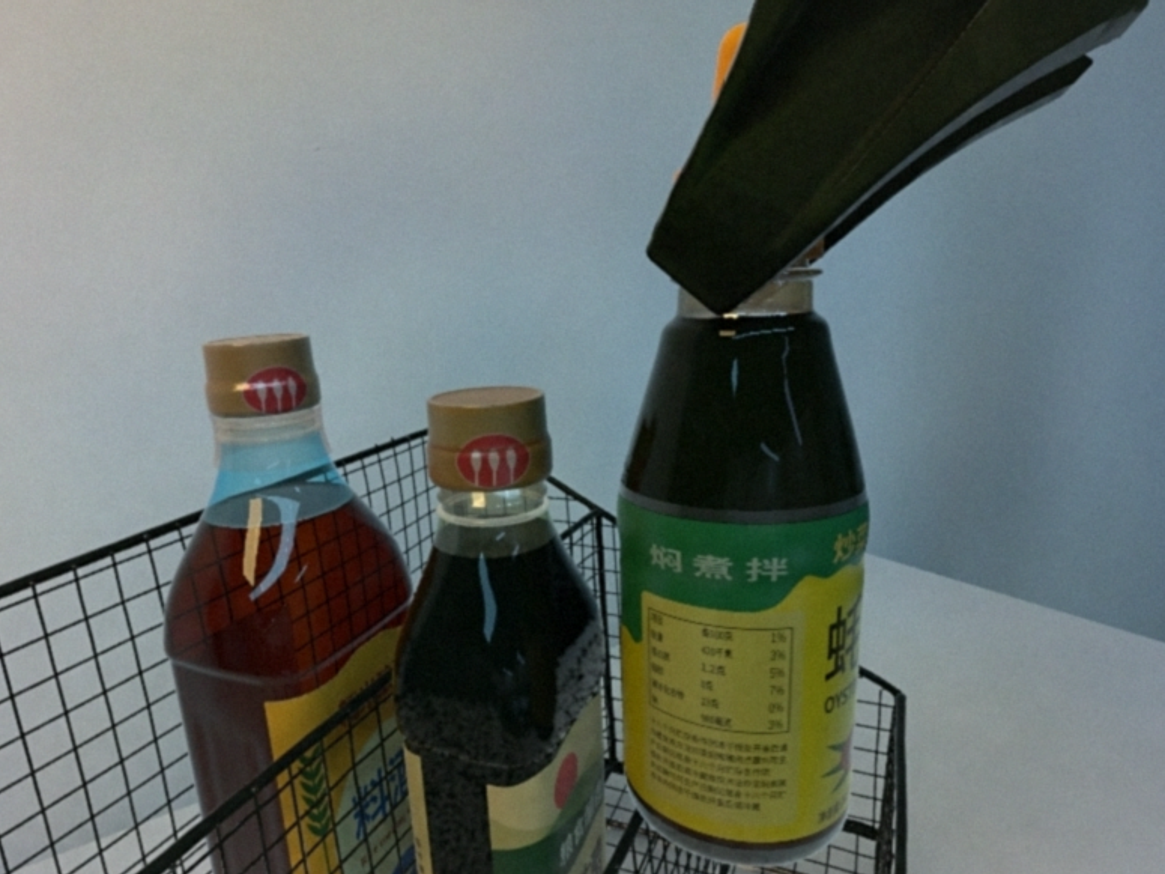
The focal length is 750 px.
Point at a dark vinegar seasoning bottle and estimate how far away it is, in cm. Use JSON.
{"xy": [516, 728], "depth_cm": 18.9}
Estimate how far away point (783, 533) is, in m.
0.15
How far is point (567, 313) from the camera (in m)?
0.56
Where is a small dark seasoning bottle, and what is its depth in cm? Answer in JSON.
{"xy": [704, 709], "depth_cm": 16.3}
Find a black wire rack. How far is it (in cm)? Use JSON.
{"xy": [218, 817], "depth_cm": 17.9}
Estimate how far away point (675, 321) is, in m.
0.16
